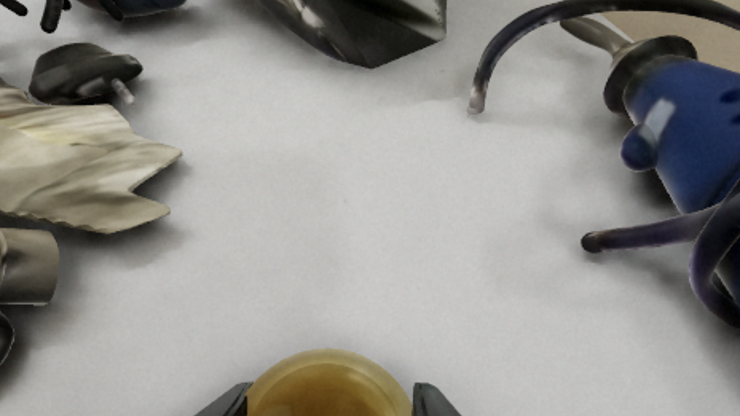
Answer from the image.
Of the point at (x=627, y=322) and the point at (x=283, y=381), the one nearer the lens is the point at (x=283, y=381).
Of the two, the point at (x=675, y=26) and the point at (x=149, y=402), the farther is the point at (x=675, y=26).
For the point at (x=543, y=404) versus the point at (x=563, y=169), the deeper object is the point at (x=563, y=169).
